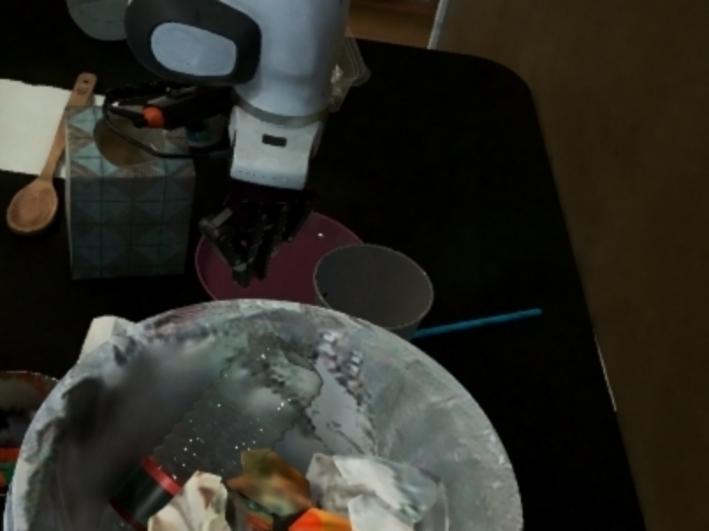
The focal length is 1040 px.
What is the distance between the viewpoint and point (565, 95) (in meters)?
1.33

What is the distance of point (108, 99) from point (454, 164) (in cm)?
49.7

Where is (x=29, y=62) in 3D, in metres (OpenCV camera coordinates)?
(-0.401, -0.250, 1.288)

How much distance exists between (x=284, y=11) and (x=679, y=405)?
474mm

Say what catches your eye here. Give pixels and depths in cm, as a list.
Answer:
- brown wooden spoon (43,206): 108.7 cm

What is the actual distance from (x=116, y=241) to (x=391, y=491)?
49.8cm

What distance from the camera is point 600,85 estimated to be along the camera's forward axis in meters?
1.21

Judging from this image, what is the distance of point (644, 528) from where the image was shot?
930mm

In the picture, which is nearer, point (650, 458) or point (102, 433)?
point (102, 433)

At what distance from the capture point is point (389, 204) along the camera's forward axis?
120.9 centimetres

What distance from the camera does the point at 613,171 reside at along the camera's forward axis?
113.2 cm

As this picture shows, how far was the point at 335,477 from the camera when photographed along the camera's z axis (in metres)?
0.67

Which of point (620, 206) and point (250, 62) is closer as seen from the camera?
point (250, 62)

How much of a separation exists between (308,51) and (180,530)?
415mm

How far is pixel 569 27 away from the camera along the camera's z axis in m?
1.35

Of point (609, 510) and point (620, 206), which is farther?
point (620, 206)

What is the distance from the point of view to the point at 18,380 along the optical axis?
2.831ft

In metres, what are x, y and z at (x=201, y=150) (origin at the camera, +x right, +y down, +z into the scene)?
(-0.179, -0.135, 1.220)
